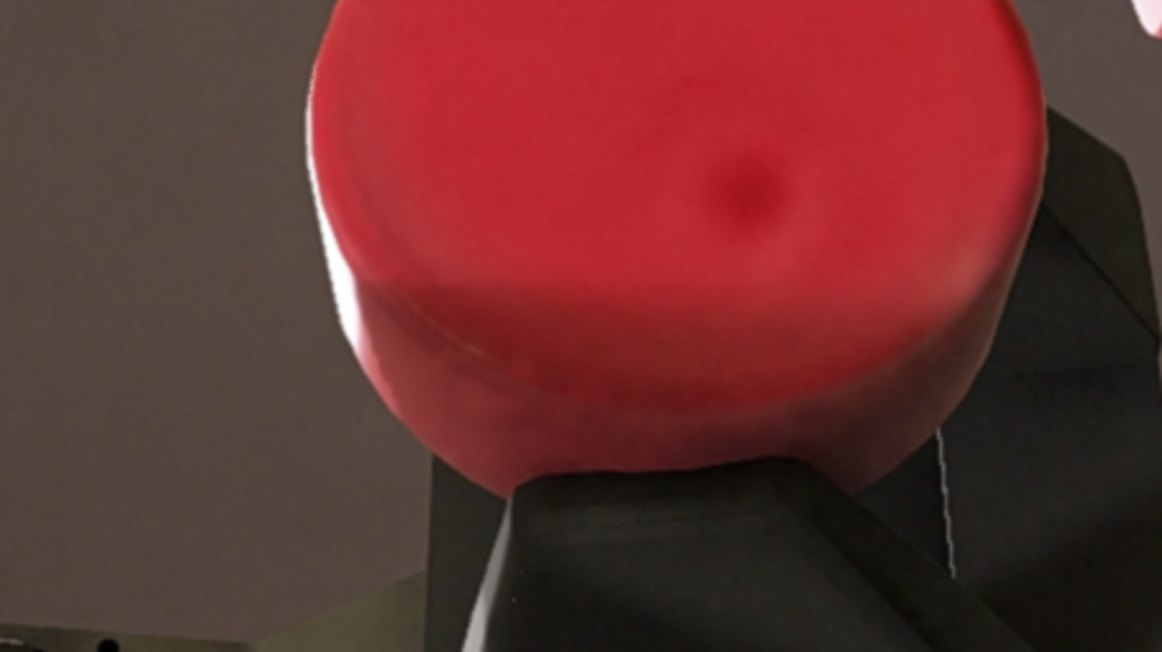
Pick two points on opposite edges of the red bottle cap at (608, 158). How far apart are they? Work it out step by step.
True size ≈ 3.6 cm
Opposite edges: (308, 163), (1045, 152)
Apparent size = √((1045 − 308)² + (163 − 152)²) = 737 px
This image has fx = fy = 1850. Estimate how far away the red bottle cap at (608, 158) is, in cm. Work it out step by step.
Distance = focal length × true size ÷ apparent size = 1850 × 3.6 ÷ 737 = 9.0 cm
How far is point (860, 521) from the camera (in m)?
0.093
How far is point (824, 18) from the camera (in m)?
0.095
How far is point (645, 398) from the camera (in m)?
0.085
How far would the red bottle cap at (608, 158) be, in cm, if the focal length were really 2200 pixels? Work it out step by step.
Distance = focal length × true size ÷ apparent size = 2200 × 3.6 ÷ 737 = 10.7 cm
